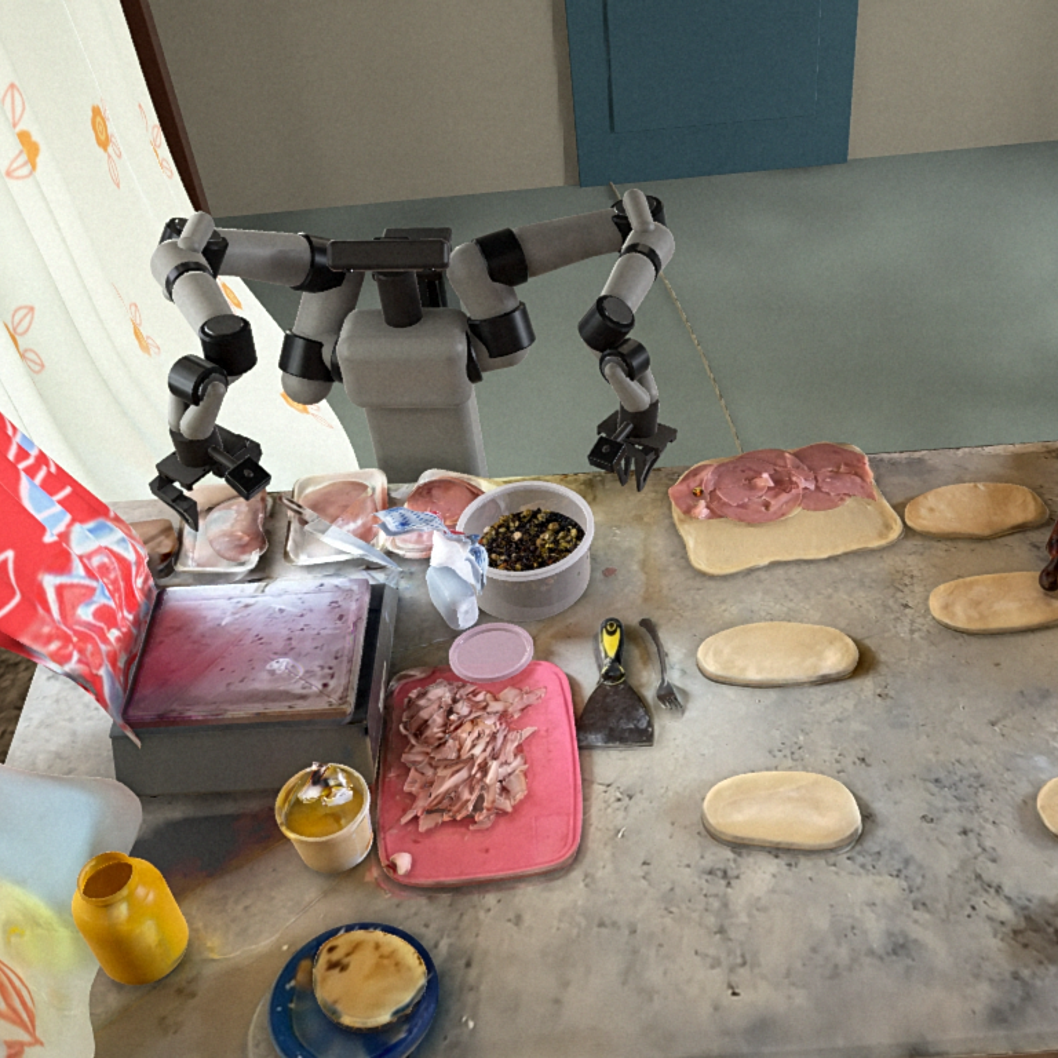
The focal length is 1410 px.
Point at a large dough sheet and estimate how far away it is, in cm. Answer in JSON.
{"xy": [745, 544], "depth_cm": 211.5}
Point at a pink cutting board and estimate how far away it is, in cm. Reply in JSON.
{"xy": [506, 854], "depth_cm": 173.5}
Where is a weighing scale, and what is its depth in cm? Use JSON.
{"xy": [251, 670], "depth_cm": 182.5}
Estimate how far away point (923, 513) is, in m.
2.141
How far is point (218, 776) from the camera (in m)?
1.799
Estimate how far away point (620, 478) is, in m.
2.071
